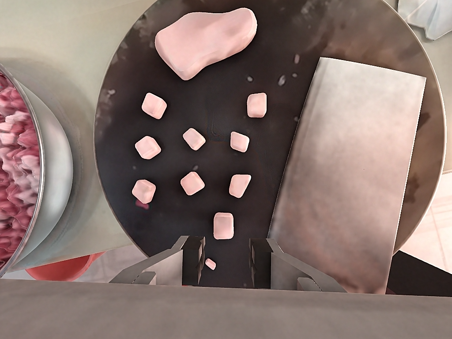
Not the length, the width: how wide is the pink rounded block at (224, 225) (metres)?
0.016 m
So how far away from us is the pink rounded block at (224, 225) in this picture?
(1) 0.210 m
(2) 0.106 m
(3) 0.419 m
2
